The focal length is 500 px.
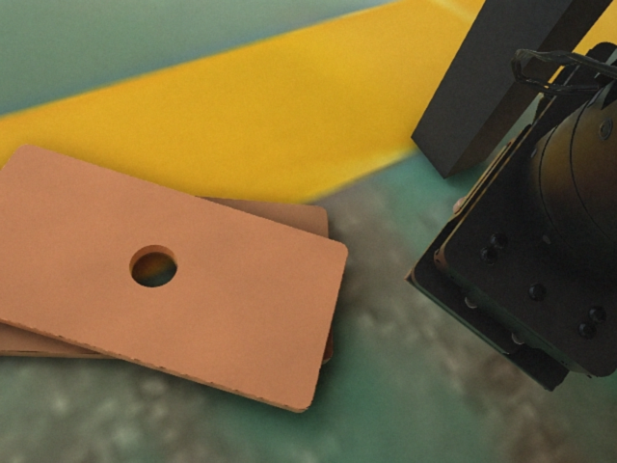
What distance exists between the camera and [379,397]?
0.907ft

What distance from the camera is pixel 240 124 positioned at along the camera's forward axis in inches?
13.87

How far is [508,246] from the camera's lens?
0.162 meters

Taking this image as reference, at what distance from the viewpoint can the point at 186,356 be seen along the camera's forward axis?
250mm

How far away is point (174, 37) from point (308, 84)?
110 mm

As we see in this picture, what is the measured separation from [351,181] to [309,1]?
19.0 centimetres

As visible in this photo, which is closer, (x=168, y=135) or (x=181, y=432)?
(x=181, y=432)

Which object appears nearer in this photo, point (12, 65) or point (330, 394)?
point (330, 394)

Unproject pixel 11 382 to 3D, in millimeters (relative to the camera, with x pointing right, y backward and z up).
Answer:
(-149, -247, -75)

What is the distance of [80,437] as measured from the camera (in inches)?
9.50

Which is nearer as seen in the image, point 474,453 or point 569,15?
point 569,15

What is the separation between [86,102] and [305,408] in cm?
24.8

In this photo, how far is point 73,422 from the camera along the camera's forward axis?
24.4 cm

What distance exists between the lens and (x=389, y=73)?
0.406 m

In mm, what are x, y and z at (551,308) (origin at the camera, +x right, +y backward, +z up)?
(78, -159, -25)

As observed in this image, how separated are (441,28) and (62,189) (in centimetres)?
34.6

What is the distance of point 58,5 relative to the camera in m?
0.377

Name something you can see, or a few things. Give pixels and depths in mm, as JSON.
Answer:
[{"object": "panel", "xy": [262, 345], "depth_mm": 260}]
